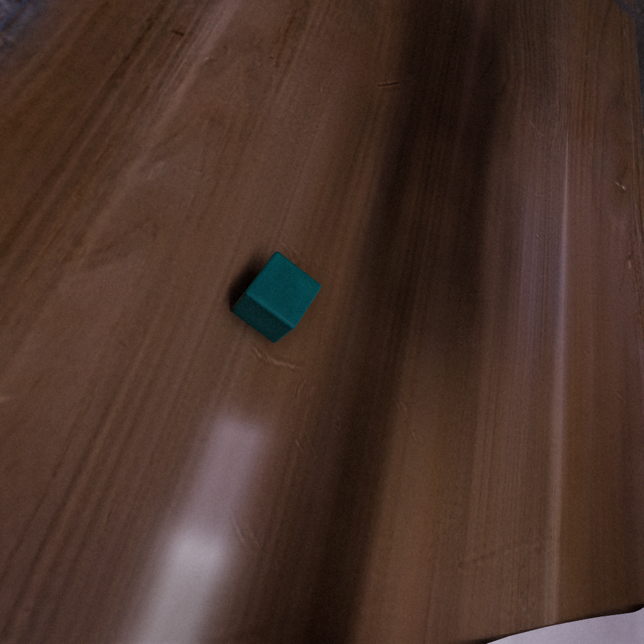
[request] What distance is the surface at (x=516, y=400) from the camera at?
1) 84.3 centimeters
2) 26.7 centimeters
3) 47.5 centimeters
[reply] 2)
[request] What's the depth of the surface at (x=19, y=404) in this frame?
1) 29.3 centimeters
2) 53.2 centimeters
3) 16.1 centimeters
4) 8.9 centimeters
[reply] 3)
[request] Work out whether the surface at (x=570, y=565) or the surface at (x=395, y=514) is the more distant one.
1) the surface at (x=570, y=565)
2) the surface at (x=395, y=514)
[reply] 1)
[request] Distance of the surface at (x=87, y=346) from the lens?
1) 17.7 centimeters
2) 8.8 centimeters
[reply] 1)
[request] Give me the range from the camera to the surface at (x=126, y=390).
1) 9.8 centimeters
2) 17.8 centimeters
[reply] 2)
[request] How far away does the surface at (x=160, y=187) sit from the point where this was shot?
1) 21.1 centimeters
2) 40.2 centimeters
[reply] 1)
[request] Measure how far the surface at (x=160, y=187) and the surface at (x=516, y=400) are from each other.
1) 23.0 centimeters
2) 59.3 centimeters
3) 95.1 centimeters
4) 37.0 centimeters
[reply] 1)
